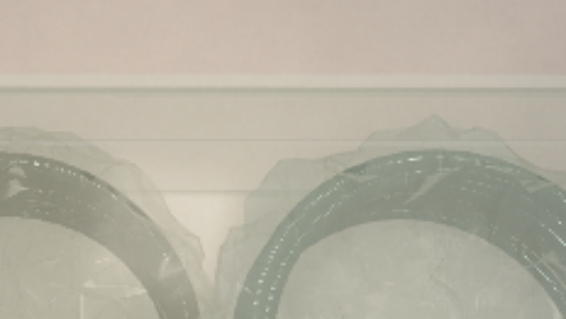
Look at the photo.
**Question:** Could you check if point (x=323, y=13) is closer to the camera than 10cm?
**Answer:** nope

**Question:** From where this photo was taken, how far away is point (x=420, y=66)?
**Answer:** 21.5cm

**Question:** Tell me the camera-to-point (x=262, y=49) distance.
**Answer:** 21.3cm

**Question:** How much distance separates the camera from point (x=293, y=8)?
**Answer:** 21.7cm

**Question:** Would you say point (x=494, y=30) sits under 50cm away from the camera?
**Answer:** yep

